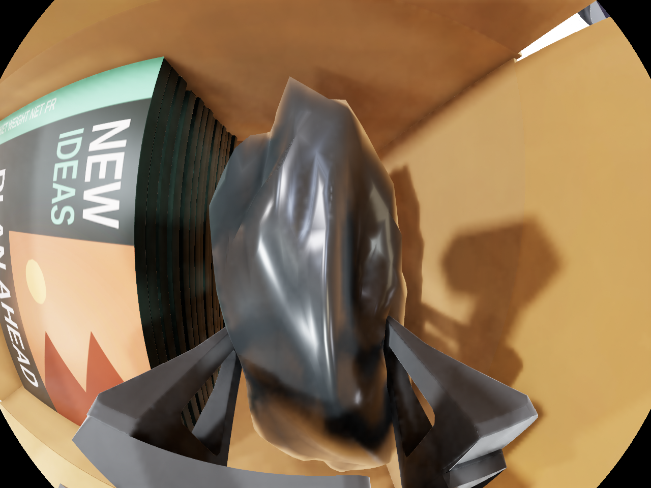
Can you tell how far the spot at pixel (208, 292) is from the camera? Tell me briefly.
20.8 cm, roughly.
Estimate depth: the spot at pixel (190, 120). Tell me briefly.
Maybe 12.8 cm.
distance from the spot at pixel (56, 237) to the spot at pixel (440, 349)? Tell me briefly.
Roughly 23.2 cm.
